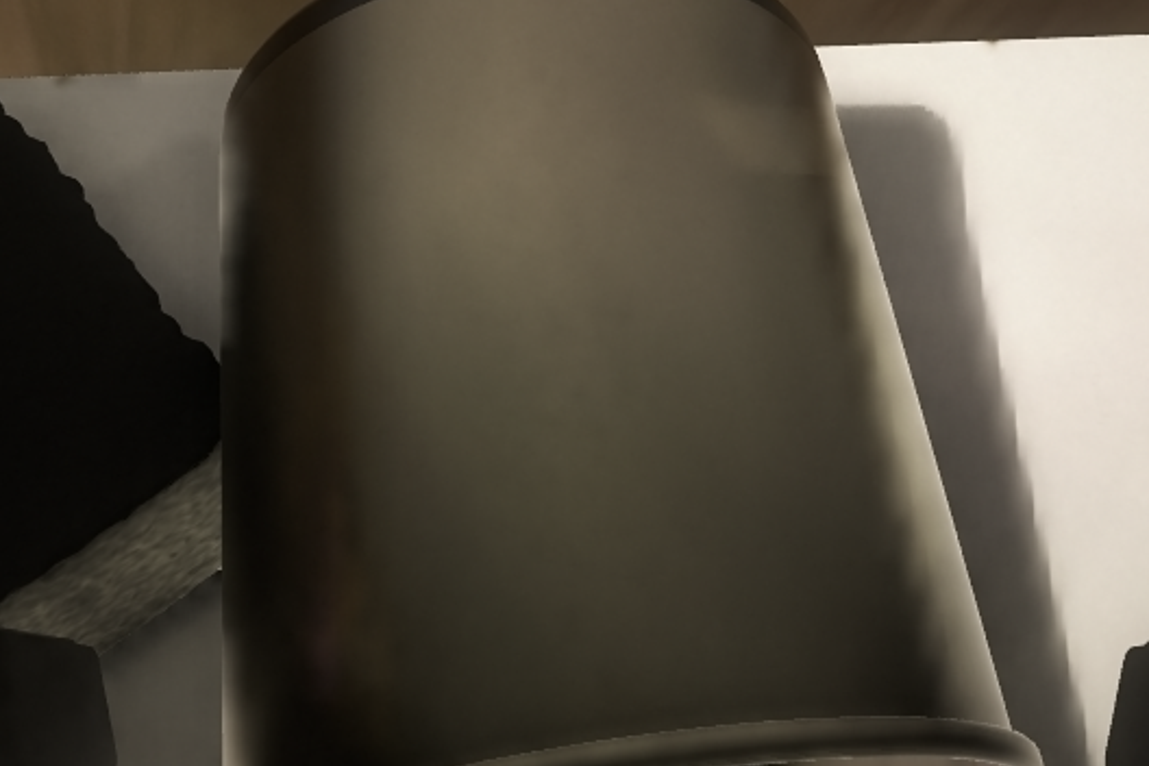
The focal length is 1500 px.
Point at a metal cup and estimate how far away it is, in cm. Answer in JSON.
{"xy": [619, 649], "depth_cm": 9.6}
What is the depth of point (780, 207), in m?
0.119
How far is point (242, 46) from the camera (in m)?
0.749
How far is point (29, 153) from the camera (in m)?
0.151
